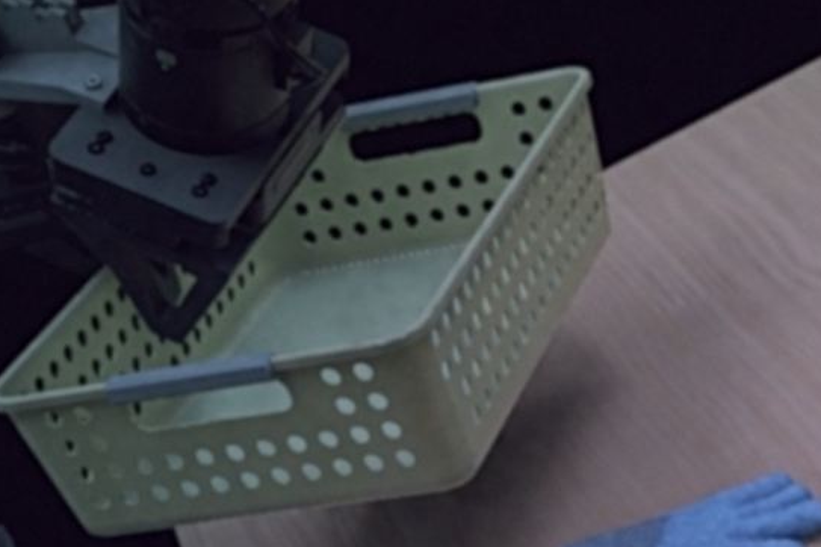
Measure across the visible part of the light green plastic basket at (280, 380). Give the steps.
Physical size ~ 27.1 cm
Edge pixels: (21, 356), (592, 265)
Apparent size = sqrt((592 - 21)**2 + (356 - 265)**2) = 578 px
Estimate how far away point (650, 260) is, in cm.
136.8
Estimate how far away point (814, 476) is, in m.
1.121
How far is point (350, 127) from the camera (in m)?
1.261
